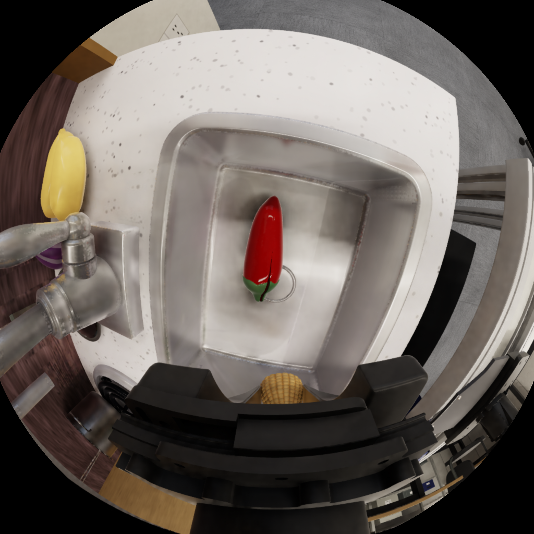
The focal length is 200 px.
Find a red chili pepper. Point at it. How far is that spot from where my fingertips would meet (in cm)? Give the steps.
Where the fingertips would meet: pixel (280, 389), depth ≈ 13.9 cm
Red chili pepper: pixel (262, 247), depth ≈ 15.0 cm
Forward = object depth − fingertip depth = 15.0 − 13.9 = 1.1 cm
Right of the fingertips ≈ -1.4 cm
Down from the fingertips ≈ -11.2 cm
Total distance = √(forward² + right² + down²) = √(1.1² + (-1.4)² + (-11.2)²) = 11.3 cm
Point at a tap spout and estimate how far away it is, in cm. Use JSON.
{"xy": [45, 317], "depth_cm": 5.8}
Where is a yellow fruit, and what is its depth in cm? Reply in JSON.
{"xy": [55, 202], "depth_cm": 8.3}
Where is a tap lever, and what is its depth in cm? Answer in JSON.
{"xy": [76, 253], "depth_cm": 7.9}
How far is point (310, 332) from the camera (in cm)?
20.4
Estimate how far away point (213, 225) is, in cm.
17.9
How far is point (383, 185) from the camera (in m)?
0.12
